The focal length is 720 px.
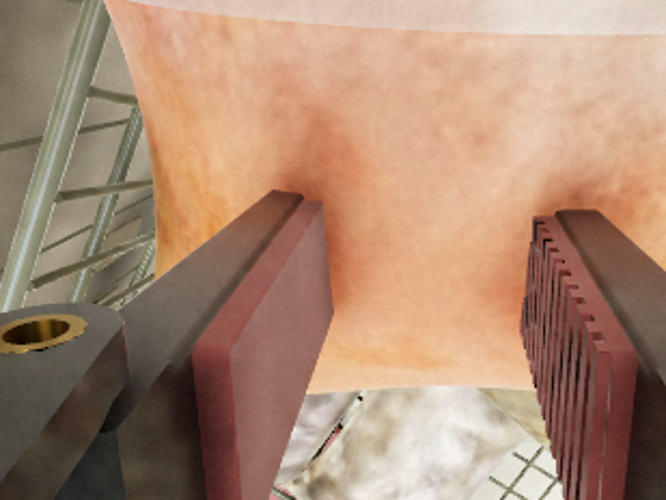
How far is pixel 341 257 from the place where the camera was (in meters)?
0.112

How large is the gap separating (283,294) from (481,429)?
1.305 ft

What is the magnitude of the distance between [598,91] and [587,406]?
4.4 cm

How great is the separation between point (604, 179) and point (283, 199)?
1.78 inches

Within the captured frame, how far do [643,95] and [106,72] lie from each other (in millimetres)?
431

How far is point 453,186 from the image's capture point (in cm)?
9.7

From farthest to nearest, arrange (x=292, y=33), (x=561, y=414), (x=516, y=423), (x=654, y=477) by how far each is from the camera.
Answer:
1. (x=516, y=423)
2. (x=292, y=33)
3. (x=561, y=414)
4. (x=654, y=477)

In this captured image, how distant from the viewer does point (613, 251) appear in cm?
7.8

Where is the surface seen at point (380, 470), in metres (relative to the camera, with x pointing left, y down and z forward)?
(-0.031, 0.140, 0.453)

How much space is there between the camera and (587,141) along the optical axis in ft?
0.295

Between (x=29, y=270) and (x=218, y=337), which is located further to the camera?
(x=29, y=270)

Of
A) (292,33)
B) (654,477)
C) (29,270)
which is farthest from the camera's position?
(29,270)

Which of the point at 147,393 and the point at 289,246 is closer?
the point at 147,393

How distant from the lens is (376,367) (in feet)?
0.428

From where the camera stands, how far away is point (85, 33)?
7.15 inches

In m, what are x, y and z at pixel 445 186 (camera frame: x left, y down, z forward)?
(-0.016, -0.009, 0.097)

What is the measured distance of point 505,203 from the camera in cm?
9.7

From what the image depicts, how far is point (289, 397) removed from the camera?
85 mm

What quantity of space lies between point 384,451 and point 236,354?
1.349ft

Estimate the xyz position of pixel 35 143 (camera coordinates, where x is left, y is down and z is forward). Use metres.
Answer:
(0.160, -0.058, 0.416)

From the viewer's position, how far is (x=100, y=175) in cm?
52.8

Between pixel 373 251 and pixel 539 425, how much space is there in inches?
14.13

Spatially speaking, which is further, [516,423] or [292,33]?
[516,423]
